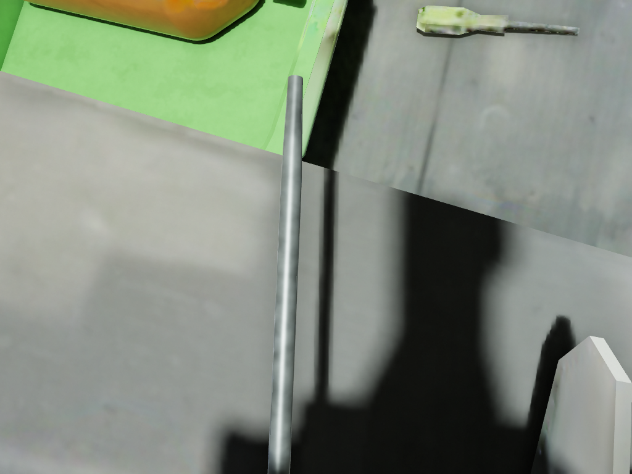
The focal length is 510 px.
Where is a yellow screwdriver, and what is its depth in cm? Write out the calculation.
Pixel: (459, 20)
Opposite edges: (417, 18), (579, 28)
Apparent size = √((579 - 417)² + (28 - 18)²) = 162 px
Physical size ≈ 10.8 cm
Depth = focal length × physical size / apparent size = 510 × 10.8 / 162 = 34.0 cm
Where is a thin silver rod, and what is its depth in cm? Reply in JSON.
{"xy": [277, 462], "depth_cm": 9.7}
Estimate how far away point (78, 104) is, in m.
0.159
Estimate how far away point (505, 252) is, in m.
0.138
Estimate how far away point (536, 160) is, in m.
0.344
